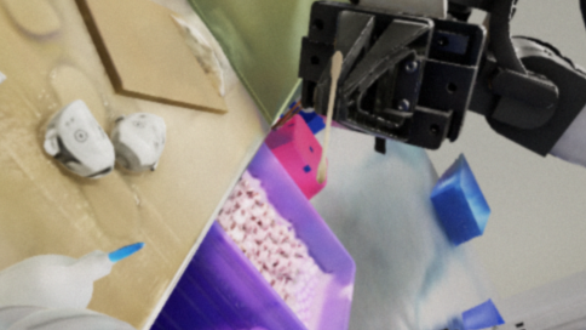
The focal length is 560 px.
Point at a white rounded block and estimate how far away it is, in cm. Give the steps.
Position in the image: (144, 141)
Edges: (138, 112), (138, 172)
Size in the image = 172 - 112 = 60 px
True size: about 5.5 cm
Distance from the camera = focal length * true size / size in the image = 560 * 5.5 / 60 = 51.3 cm
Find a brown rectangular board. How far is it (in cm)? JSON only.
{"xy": [174, 77], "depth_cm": 60.9}
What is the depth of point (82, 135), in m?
0.418
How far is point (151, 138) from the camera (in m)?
0.488
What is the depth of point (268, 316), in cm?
122.7
